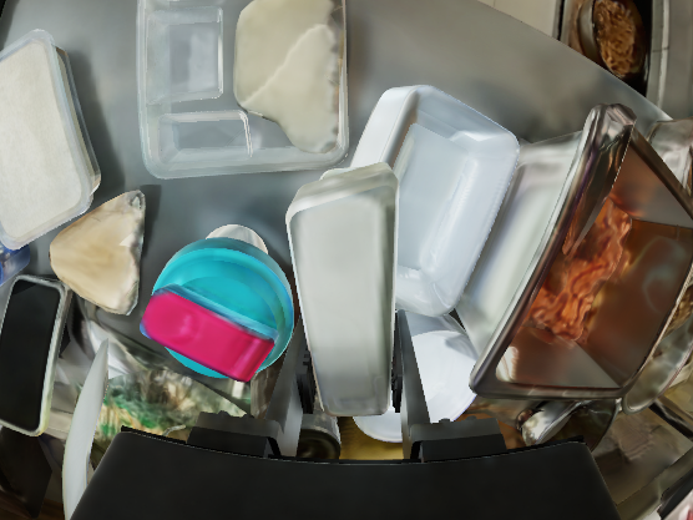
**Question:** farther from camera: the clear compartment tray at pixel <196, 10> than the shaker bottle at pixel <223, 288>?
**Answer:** yes

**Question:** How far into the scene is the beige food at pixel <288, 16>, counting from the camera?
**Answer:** 251 mm

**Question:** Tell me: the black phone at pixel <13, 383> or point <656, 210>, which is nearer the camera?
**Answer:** the black phone at pixel <13, 383>

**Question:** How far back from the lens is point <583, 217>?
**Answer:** 306 mm

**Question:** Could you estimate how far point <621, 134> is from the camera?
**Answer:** 201 mm

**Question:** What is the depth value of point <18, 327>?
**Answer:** 260 mm

